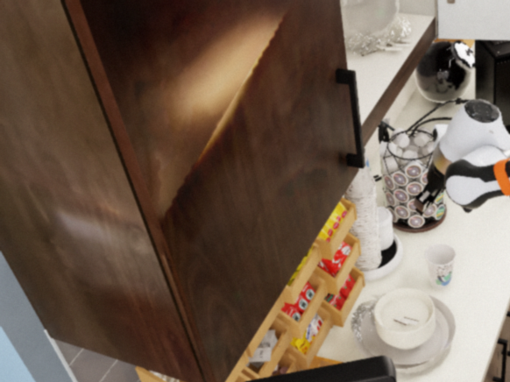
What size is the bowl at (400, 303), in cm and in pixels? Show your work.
True span: about 16.0 cm
Edges: (404, 288), (404, 349)
Apparent span = 349 - 288 = 61 px
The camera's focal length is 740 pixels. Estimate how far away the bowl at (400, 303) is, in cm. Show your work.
Depth = focal length * true span / apparent span = 740 * 16.0 / 61 = 194.1 cm
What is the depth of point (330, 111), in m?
1.343
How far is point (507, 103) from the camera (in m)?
2.472
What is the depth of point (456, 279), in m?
2.087
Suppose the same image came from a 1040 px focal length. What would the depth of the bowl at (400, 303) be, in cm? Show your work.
Depth = focal length * true span / apparent span = 1040 * 16.0 / 61 = 272.8 cm
